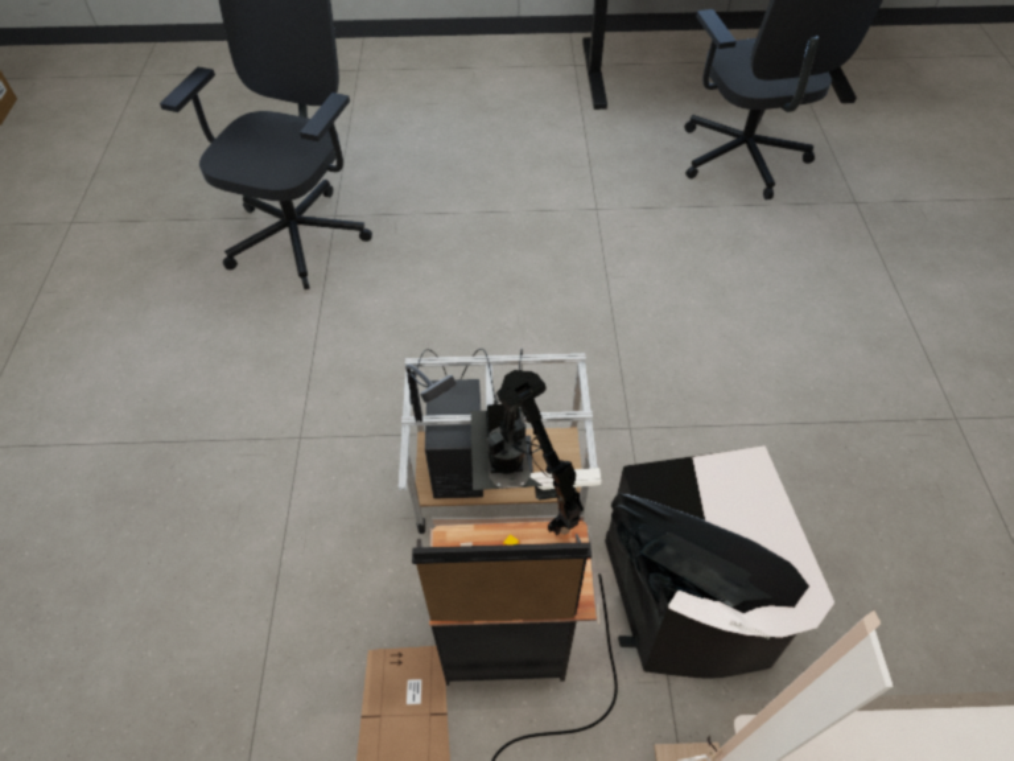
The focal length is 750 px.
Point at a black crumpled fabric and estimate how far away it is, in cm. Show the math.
Location: (695, 562)
Edges: (616, 538), (795, 605)
Span in pixels = sqrt((795 - 616)^2 + (605 - 538)^2) = 191 px
Physical span ≈ 49.2 cm
Depth = focal length * physical span / span in pixels = 750 * 49.2 / 191 = 193.2 cm
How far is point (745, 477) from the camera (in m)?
2.07
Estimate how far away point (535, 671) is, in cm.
213.7
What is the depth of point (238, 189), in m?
2.88
